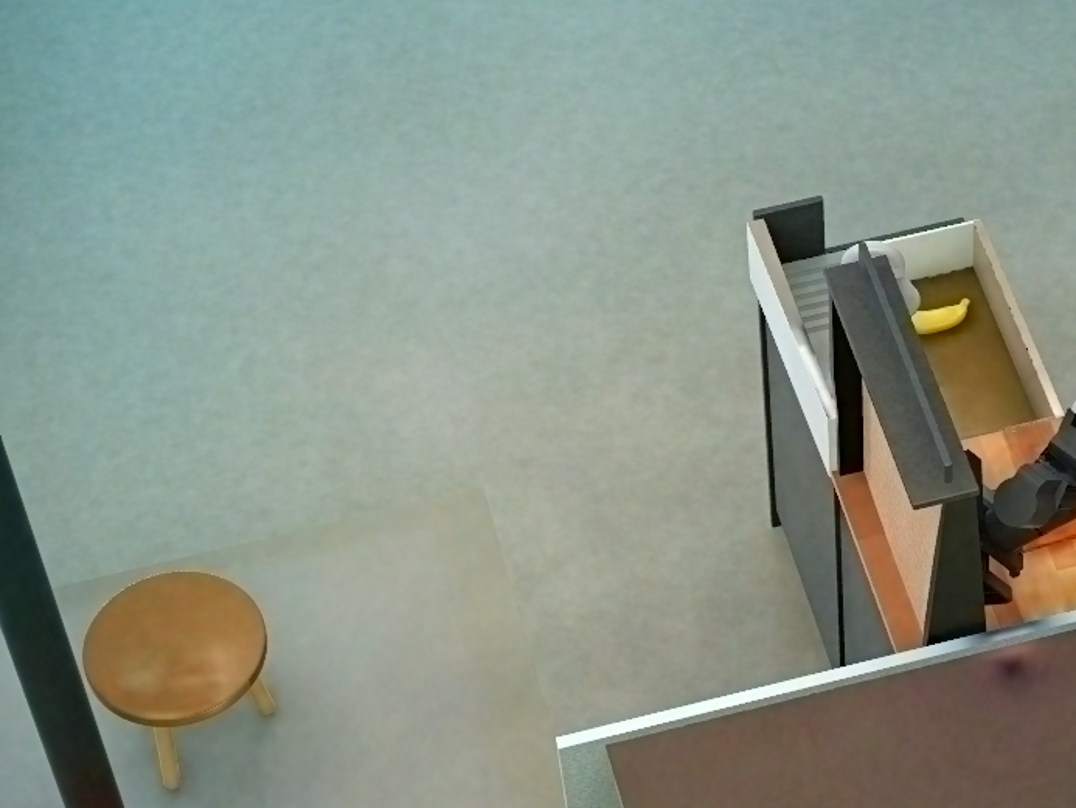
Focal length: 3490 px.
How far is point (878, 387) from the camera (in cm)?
390.2
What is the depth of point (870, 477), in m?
4.267
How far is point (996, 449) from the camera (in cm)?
431.9
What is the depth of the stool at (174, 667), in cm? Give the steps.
Real size ≈ 23.9 cm
Edge pixels: (115, 714), (256, 604)
Size in the image = √((256 - 115)² + (714 - 604)²) = 179 px
Distance = focal length · real size / size in the image = 3490 · 23.9 / 179 = 466.0 cm
